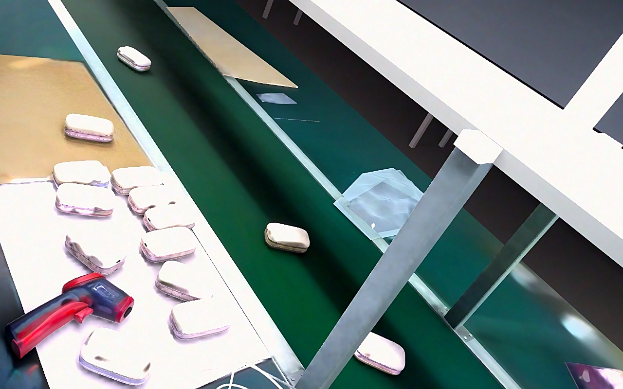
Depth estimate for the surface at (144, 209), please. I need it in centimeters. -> About 90.2 cm.
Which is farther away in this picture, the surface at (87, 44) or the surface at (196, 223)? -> The surface at (87, 44).
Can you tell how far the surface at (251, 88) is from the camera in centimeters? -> About 161.3 cm.
